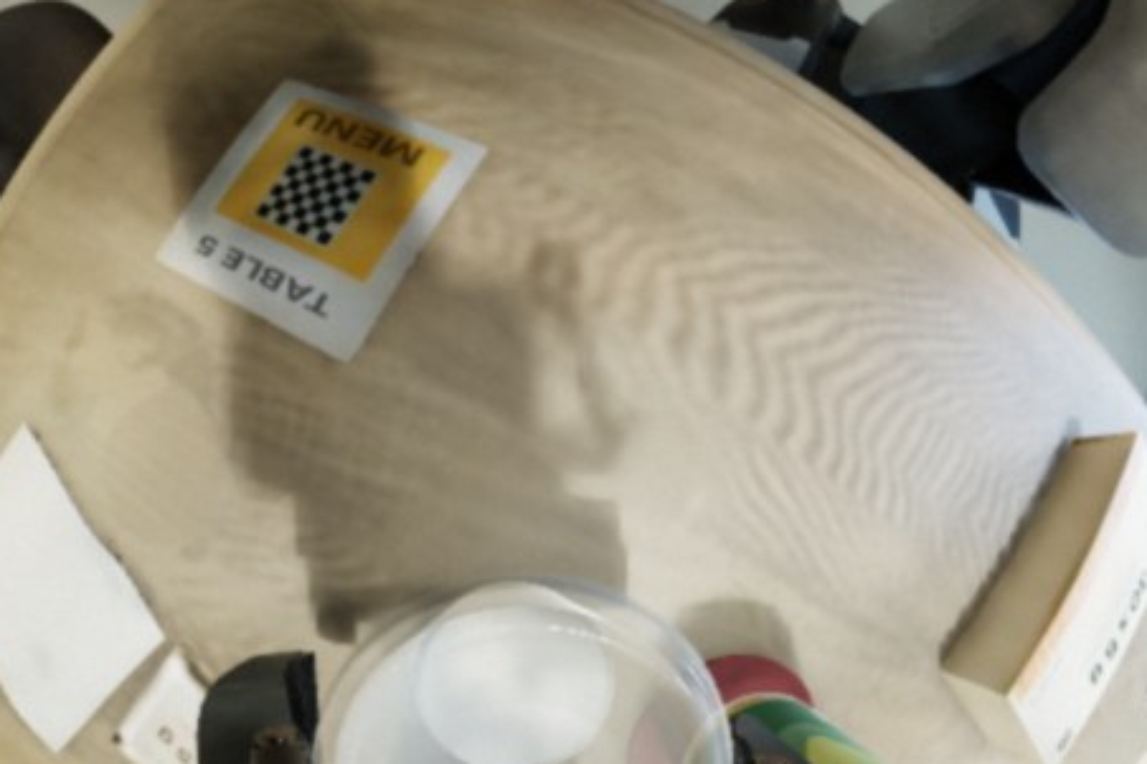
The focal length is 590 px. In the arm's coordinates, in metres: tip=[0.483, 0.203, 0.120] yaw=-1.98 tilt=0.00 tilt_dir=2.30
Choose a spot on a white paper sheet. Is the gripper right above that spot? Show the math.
White paper sheet: pixel (29, 562)
Where the gripper would land: (516, 685)
Error right in the image ≈ -0.238 m
Error up in the image ≈ 0.024 m
Image right, in the arm's axes = (cos(yaw), sin(yaw)) = (cos(-1.98), sin(-1.98)) = (-0.398, -0.917)
Image up, in the arm's axes = (-sin(yaw), cos(yaw)) = (0.917, -0.398)
Move = error right × image right + error up × image up = -0.238 × (-0.398, -0.917) + 0.024 × (0.917, -0.398) = (0.117, 0.209) m
New position = tip + move = (0.483, 0.203) + (0.117, 0.209) = (0.600, 0.412) m
Distance to move = √(0.117² + 0.209²) = 0.240 m
Lined up (within 0.02 m)? 0.240 ≥ 0.02, so no
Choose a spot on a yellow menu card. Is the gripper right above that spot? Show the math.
Yellow menu card: pixel (280, 222)
Where the gripper would land: (516, 685)
Error right in the image ≈ -0.102 m
Error up in the image ≈ 0.179 m
Image right, in the arm's axes = (cos(yaw), sin(yaw)) = (cos(-1.98), sin(-1.98)) = (-0.398, -0.917)
Image up, in the arm's axes = (-sin(yaw), cos(yaw)) = (0.917, -0.398)
Move = error right × image right + error up × image up = -0.102 × (-0.398, -0.917) + 0.179 × (0.917, -0.398) = (0.205, 0.022) m
New position = tip + move = (0.483, 0.203) + (0.205, 0.022) = (0.688, 0.225) m
Distance to move = √(0.205² + 0.022²) = 0.206 m
Lined up (within 0.02 m)? 0.206 ≥ 0.02, so no
